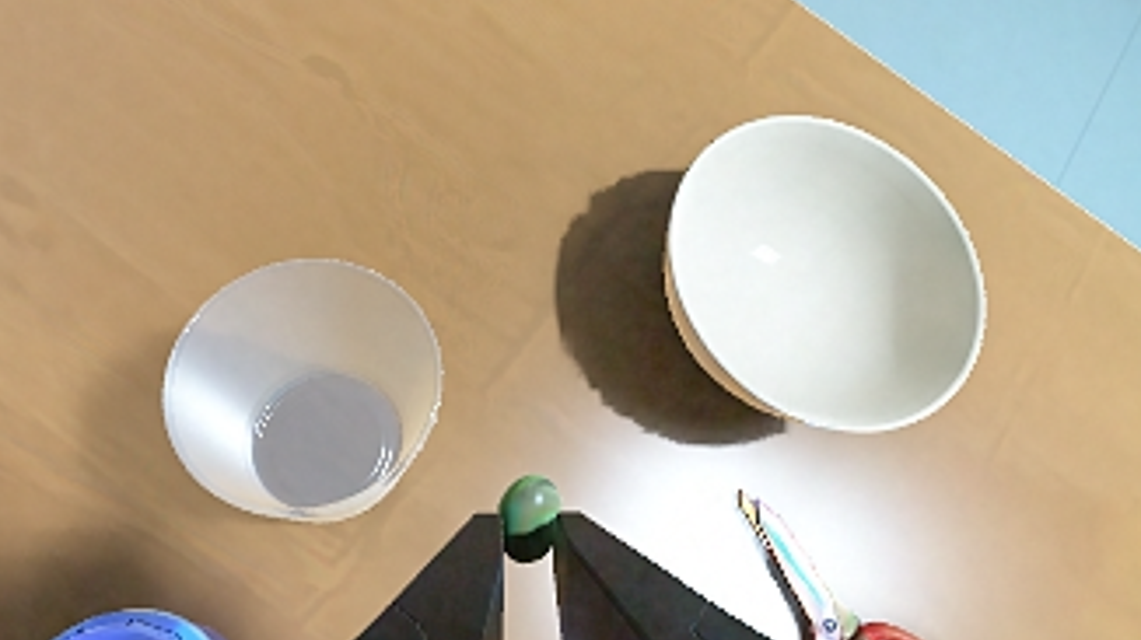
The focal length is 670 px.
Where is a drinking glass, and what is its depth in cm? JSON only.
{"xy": [281, 393], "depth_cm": 27.9}
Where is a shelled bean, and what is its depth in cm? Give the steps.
Position in the image: (523, 522)
Edge pixels: (530, 475), (530, 563)
Span in pixels = 563 - 475 = 88 px
True span ~ 1.4 cm
Distance from the camera = focal length * true span / span in pixels = 670 * 1.4 / 88 = 10.7 cm
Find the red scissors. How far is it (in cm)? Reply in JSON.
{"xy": [789, 561], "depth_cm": 30.1}
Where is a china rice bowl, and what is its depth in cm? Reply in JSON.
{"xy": [890, 316], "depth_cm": 32.0}
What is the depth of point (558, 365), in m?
0.32
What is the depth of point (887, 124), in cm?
38.9
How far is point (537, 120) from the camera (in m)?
0.35
